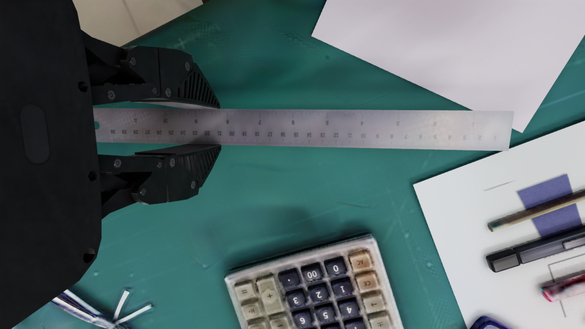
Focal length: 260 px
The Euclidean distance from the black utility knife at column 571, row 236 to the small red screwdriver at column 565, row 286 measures 47 mm.
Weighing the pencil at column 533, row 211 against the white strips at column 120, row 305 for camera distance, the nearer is the pencil.
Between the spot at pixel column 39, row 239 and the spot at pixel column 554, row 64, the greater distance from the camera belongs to the spot at pixel column 554, row 64.
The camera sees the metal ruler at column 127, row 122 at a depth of 210 mm.
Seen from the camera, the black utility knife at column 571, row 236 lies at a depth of 228 mm.
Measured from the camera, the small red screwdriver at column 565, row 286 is 235 mm away.
